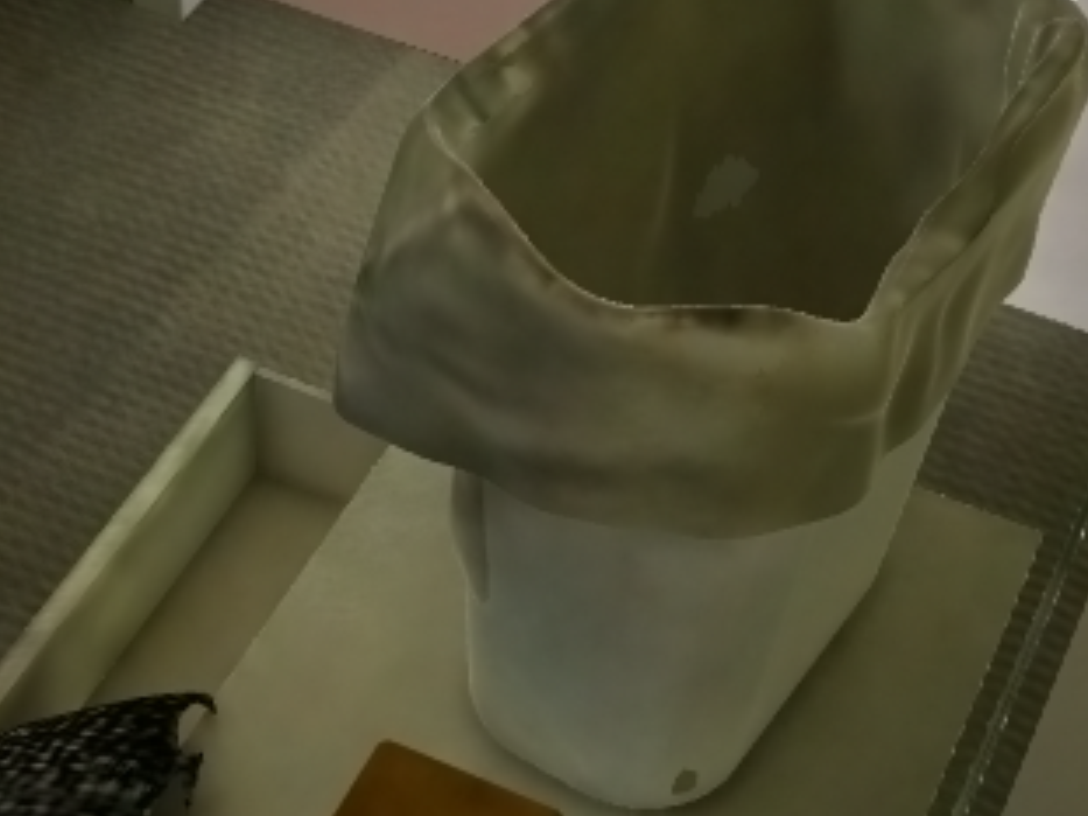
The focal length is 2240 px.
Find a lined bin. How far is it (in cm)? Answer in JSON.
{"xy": [781, 187], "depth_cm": 95.6}
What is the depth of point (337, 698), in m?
0.969
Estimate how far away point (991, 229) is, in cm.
75.9
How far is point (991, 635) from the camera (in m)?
1.013
